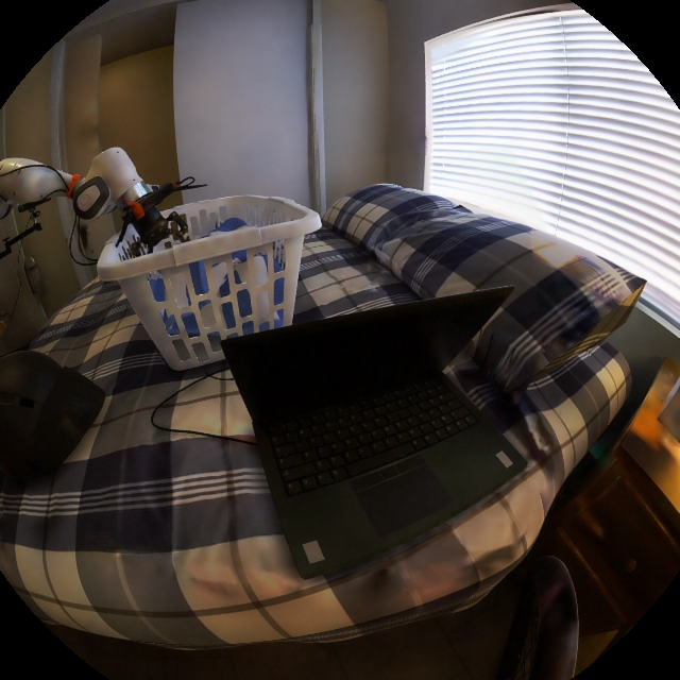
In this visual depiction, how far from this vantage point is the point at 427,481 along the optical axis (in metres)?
0.31

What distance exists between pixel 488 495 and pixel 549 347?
23.6 cm

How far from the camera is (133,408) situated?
37.2 centimetres

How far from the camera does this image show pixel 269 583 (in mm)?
208

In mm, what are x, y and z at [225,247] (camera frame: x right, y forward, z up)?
(-153, 344, 124)

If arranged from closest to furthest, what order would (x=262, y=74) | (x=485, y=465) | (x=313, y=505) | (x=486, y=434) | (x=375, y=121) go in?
(x=313, y=505)
(x=485, y=465)
(x=486, y=434)
(x=262, y=74)
(x=375, y=121)

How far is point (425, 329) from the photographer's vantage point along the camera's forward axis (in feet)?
0.99

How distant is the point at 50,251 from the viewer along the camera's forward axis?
1.15 meters

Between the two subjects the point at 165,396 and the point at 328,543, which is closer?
the point at 328,543

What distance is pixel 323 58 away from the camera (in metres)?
1.20

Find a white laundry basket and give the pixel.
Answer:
[132,271]

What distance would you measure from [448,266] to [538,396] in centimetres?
33.4

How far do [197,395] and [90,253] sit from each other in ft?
6.85

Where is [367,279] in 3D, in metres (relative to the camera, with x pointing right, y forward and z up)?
(0.073, 0.752, 0.163)

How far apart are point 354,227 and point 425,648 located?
144.7 centimetres

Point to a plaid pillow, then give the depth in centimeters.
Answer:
(583, 310), 34.9 centimeters

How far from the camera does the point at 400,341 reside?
0.999 feet

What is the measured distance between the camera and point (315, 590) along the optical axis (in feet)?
0.70

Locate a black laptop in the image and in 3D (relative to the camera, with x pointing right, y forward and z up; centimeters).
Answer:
(384, 420), at (6.3, 38.9, -11.4)

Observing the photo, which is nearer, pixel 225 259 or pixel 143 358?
pixel 225 259
